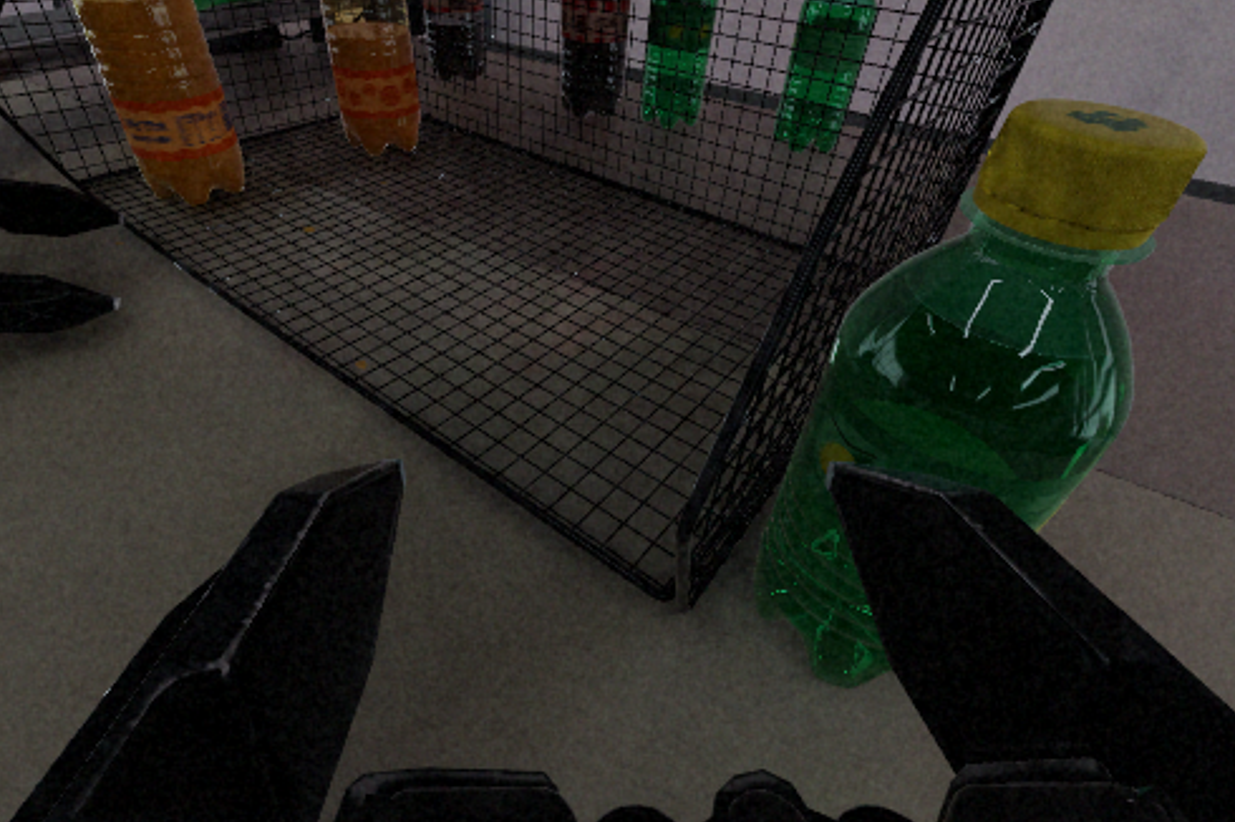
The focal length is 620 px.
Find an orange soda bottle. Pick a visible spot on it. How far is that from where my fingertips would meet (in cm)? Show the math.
Where the fingertips would meet: at (619, 472), depth ≈ 10.7 cm
Orange soda bottle: at (354, 31), depth ≈ 43.4 cm
Forward = object depth - fingertip depth = 43.4 - 10.7 = 32.7 cm
Right of the fingertips ≈ -16.6 cm
Down from the fingertips ≈ -25.0 cm
Straight-line distance = sqrt(forward^2 + right^2 + down^2) = sqrt(32.7^2 + (-16.6)^2 + (-25.0)^2) = 44.4 cm
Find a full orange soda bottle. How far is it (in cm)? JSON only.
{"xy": [139, 74], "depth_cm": 35.6}
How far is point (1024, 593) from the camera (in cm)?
6.2
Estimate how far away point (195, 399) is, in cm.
27.3
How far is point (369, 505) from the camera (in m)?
0.087
